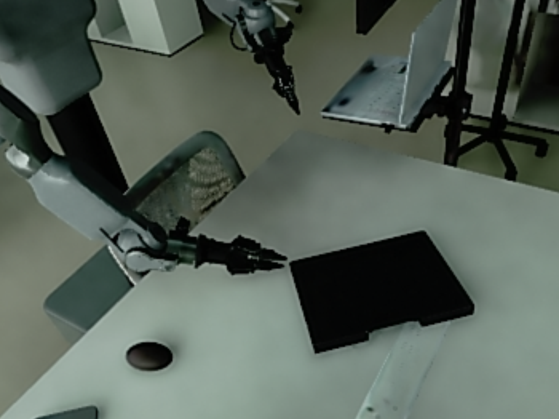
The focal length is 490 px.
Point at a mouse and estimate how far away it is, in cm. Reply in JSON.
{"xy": [147, 355], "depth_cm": 94.2}
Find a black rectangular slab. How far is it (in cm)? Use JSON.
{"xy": [432, 290], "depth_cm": 98.8}
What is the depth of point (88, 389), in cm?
93.8
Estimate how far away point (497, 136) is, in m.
2.362
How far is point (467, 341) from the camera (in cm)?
92.4
